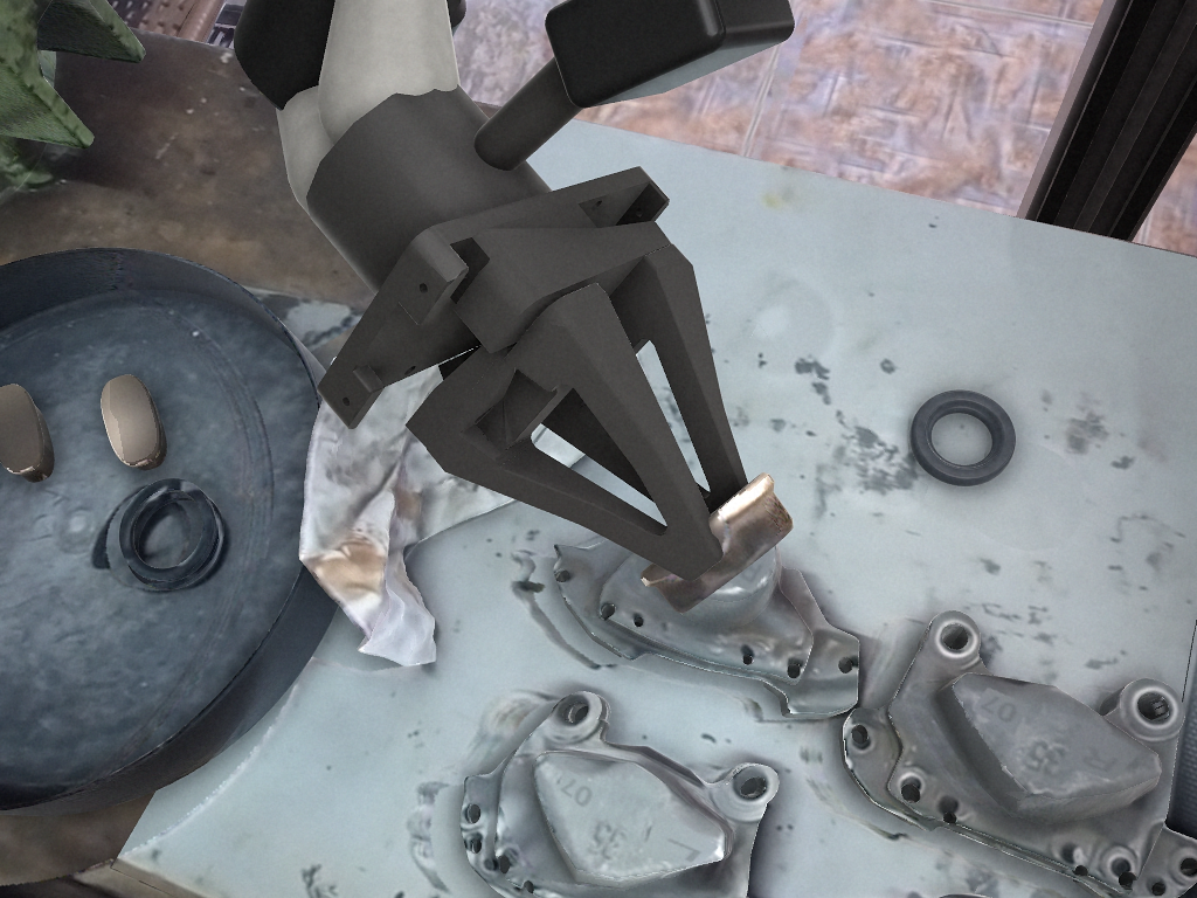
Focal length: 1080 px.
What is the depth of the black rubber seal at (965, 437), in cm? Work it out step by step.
True size ≈ 4.5 cm
Edges: (909, 437), (1015, 437)
Size in the image = 1015 - 909 = 106 px
Depth = focal length × true size / size in the image = 1080 × 4.5 / 106 = 45.8 cm
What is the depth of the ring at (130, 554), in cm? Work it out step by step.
True size ≈ 4.6 cm
Edges: (119, 530), (216, 530)
Size in the image = 216 - 119 = 97 px
Depth = focal length × true size / size in the image = 1080 × 4.6 / 97 = 51.2 cm
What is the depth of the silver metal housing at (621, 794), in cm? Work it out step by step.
True size ≈ 11.9 cm
Edges: (464, 794), (774, 794)
Size in the image = 774 - 464 = 310 px
Depth = focal length × true size / size in the image = 1080 × 11.9 / 310 = 41.5 cm
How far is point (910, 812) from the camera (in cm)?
40.0
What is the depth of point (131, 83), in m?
0.623
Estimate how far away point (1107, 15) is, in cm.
85.0
